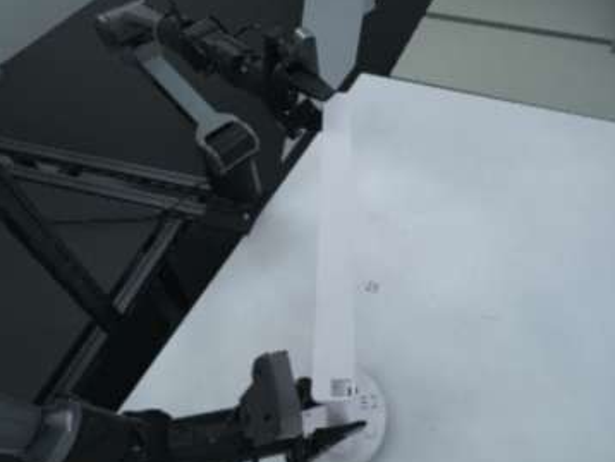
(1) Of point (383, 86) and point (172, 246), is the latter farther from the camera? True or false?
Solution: False.
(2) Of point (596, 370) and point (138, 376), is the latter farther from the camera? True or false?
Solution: True.
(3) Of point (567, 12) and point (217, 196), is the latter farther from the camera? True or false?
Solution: False.
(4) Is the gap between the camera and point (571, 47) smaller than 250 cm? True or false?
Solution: True.
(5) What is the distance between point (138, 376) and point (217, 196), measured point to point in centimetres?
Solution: Estimated: 62.1 cm.
